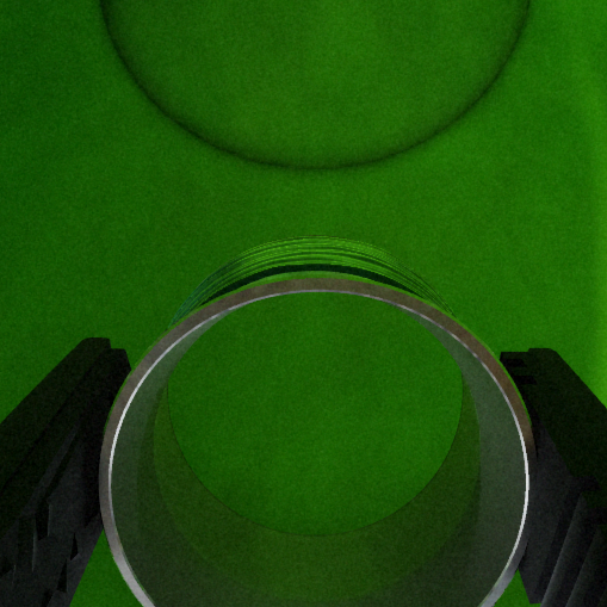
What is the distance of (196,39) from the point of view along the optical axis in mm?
297

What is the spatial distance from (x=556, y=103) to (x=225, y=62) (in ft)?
0.573

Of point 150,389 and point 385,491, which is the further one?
point 385,491

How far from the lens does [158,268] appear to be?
0.224 m

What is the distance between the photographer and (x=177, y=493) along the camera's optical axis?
80 mm

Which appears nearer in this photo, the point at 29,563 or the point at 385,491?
the point at 29,563

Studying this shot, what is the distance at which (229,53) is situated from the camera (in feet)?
0.988

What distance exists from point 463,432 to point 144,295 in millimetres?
144

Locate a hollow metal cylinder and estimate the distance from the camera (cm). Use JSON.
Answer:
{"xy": [488, 491], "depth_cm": 6.3}

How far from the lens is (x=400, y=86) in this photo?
1.014ft

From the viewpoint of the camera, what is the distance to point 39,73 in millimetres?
224

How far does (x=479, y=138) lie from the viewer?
0.283m

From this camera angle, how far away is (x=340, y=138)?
12.89 inches

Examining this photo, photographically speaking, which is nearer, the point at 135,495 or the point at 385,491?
the point at 135,495

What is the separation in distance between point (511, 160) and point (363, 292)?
22.6cm

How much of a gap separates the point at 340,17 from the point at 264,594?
0.292 meters

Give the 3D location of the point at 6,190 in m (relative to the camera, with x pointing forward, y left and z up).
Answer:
(0.187, 0.104, 0.040)

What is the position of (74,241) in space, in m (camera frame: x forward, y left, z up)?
(0.204, 0.084, 0.023)
